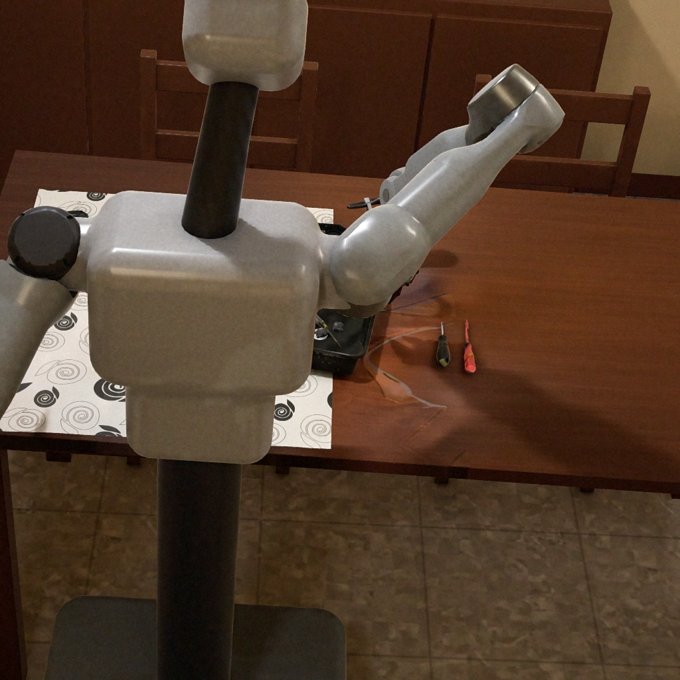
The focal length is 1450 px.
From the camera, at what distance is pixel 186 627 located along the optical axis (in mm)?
2358

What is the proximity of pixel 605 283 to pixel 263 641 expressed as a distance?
3.208 ft

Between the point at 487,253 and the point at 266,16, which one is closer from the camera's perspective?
the point at 266,16

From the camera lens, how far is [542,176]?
3395mm

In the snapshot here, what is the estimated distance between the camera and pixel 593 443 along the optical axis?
8.297ft

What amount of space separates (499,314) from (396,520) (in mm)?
824

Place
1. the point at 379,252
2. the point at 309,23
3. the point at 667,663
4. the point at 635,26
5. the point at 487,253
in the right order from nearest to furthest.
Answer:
1. the point at 379,252
2. the point at 487,253
3. the point at 667,663
4. the point at 309,23
5. the point at 635,26

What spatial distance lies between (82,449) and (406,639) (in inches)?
40.88

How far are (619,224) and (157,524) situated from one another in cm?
129.1

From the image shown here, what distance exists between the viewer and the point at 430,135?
12.831ft

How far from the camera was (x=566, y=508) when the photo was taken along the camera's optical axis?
3.510m

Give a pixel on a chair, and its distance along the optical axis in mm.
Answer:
(524,171), 3387 mm

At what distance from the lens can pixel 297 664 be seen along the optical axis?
2.762m

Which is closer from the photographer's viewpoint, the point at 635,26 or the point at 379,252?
the point at 379,252

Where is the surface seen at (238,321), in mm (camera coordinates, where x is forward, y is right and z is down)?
(1898, -133, -25)

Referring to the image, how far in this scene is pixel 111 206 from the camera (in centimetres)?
194.8

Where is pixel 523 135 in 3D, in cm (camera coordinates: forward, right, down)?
(203.5, 25.8, -28.7)

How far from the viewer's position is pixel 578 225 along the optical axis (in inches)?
119.56
